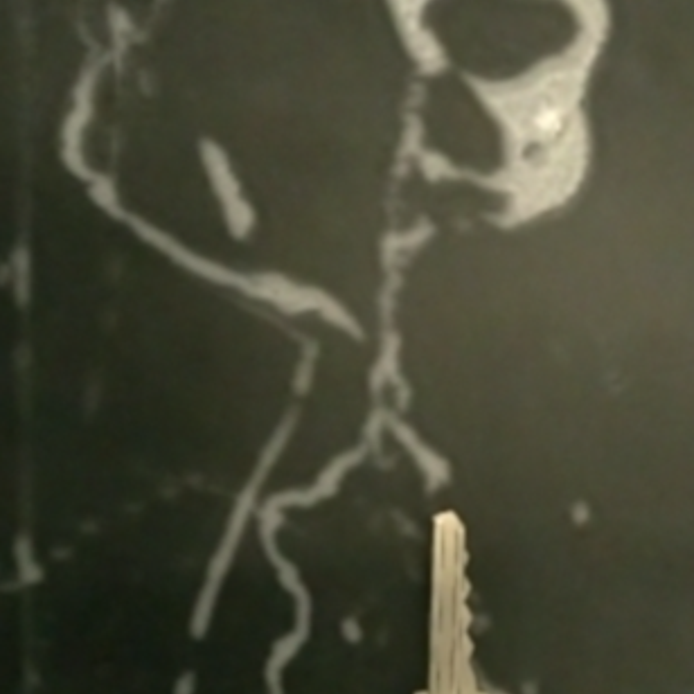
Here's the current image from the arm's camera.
(1) What's the z-distance of point <350, 156> from the camera?
Solution: 185 millimeters
(2) Based on this photo, what's the distance between point <10, 438> and point <463, 221>?
Solution: 56 millimeters
(3) In this picture, how far from the camera is point <138, 167>?
Solution: 184 millimeters
(4) Estimate how far from the lens point <535, 584> is.
Solution: 187 millimeters
(5) Give the depth of point <251, 161> relative to the camera.
Solution: 184 millimeters
(6) What's the camera depth reading for point <10, 438>?
Solution: 183 millimeters
(7) From the camera's point of view, is point <463, 221> more than 280 millimeters away?
Solution: no
